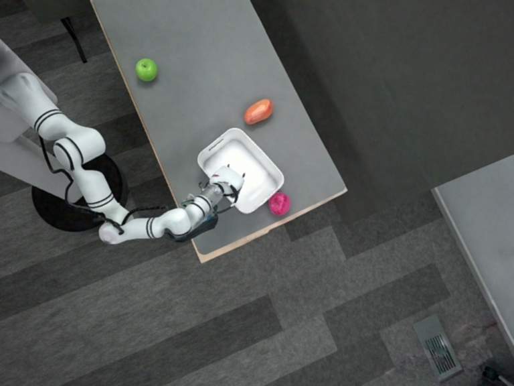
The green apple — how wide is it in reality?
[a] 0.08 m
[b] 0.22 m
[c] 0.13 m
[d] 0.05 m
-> a
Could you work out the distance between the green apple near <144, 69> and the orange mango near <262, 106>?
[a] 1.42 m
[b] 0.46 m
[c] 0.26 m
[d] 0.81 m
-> b
